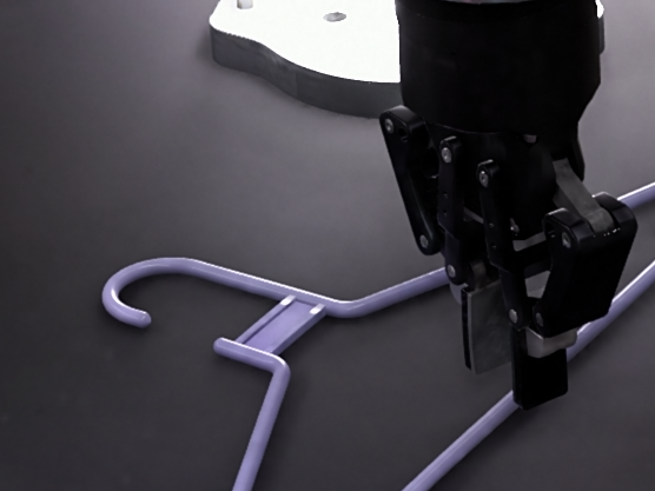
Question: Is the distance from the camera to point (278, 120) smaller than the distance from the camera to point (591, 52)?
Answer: No

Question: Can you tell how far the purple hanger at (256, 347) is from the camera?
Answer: 4.6 ft

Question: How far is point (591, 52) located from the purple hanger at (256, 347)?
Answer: 0.8 ft

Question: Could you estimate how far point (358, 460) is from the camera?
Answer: 4.4 ft

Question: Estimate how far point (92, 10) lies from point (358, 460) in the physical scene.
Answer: 1.4 ft

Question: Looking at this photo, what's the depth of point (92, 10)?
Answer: 5.6 ft

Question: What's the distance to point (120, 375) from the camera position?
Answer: 4.6 ft

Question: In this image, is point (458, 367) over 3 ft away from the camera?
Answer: Yes

